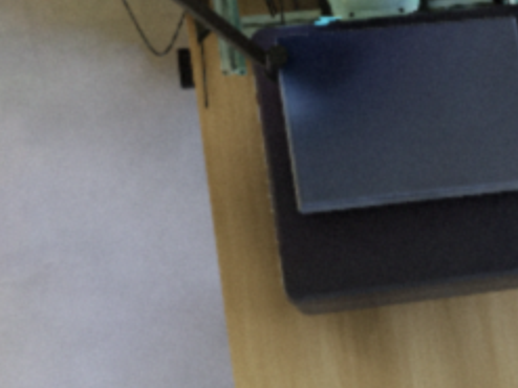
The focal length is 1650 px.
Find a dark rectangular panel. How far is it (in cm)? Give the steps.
Location: (399, 120)
Edge pixels: (400, 25), (420, 199)
Span in pixels = √((420 - 400)² + (199 - 25)²) = 175 px
Physical span ≈ 26.6 cm
Distance = focal length × physical span / span in pixels = 1650 × 26.6 / 175 = 250.8 cm
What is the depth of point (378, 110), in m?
2.369
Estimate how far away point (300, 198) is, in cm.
231.0
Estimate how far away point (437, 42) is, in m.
2.417
